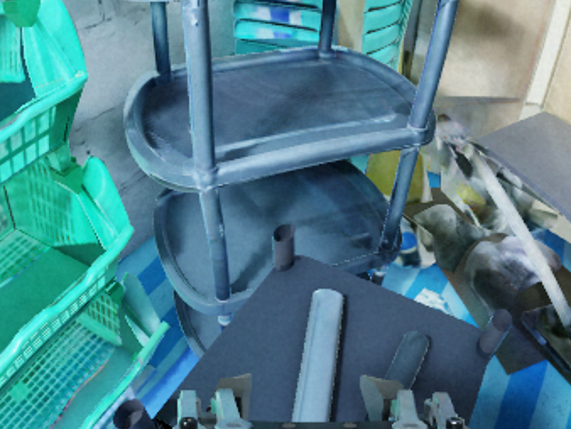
The distance between the camera and the dark grey shelf at column 183, row 130 comes out to 0.579 metres.
The straight-line distance between the dark grey shelf at column 183, row 130 and the spot at column 413, row 223 is 0.710 metres.
From the grey tube at column 318, row 392 to the spot at column 389, row 179 it is 0.967 metres.
In camera coordinates, the grey tube at column 318, row 392 has a depth of 0.357 metres.
From the lens, the spot at column 345, row 255 is about 0.750 metres away.
